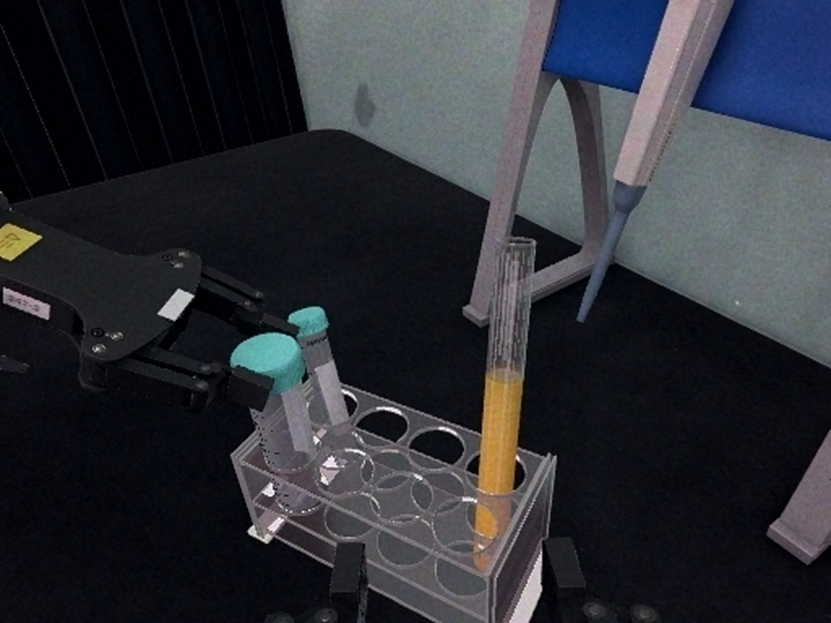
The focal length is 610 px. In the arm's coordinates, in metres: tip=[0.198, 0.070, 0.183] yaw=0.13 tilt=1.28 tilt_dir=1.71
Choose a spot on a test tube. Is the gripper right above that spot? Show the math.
Test tube: pixel (508, 335)
Going straight down, the gripper lands: below the picture
Error right in the picture ≈ 0.033 m
Error up in the picture ≈ 0.122 m
Picture right, in the arm's axes = (cos(yaw), sin(yaw)) = (cos(0.13), sin(0.13)) = (0.992, 0.130)
Picture up, in the arm's axes = (-sin(yaw), cos(yaw)) = (-0.130, 0.992)
Move = error right · picture right + error up · picture up = 0.033 · (0.992, 0.130) + 0.122 · (-0.130, 0.992) = (0.017, 0.125) m
Goal = tip + move = (0.198, 0.070) + (0.017, 0.125) = (0.215, 0.195) m
Distance to move = √(0.017² + 0.125²) = 0.126 m
Lined up (within 0.02 m)? 0.126 ≥ 0.02, so no
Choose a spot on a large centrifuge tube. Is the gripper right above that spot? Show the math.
Large centrifuge tube: pixel (284, 419)
Going straight down, the gripper lands: below the picture
Error right in the picture ≈ -0.077 m
Error up in the picture ≈ 0.113 m
Picture right, in the arm's axes = (cos(yaw), sin(yaw)) = (cos(0.13), sin(0.13)) = (0.992, 0.130)
Picture up, in the arm's axes = (-sin(yaw), cos(yaw)) = (-0.130, 0.992)
Move = error right · picture right + error up · picture up = -0.077 · (0.992, 0.130) + 0.113 · (-0.130, 0.992) = (-0.091, 0.102) m
Goal = tip + move = (0.198, 0.070) + (-0.091, 0.102) = (0.107, 0.172) m
Distance to move = √((-0.091)² + 0.102²) = 0.137 m
Lined up (within 0.02 m)? 0.137 ≥ 0.02, so no
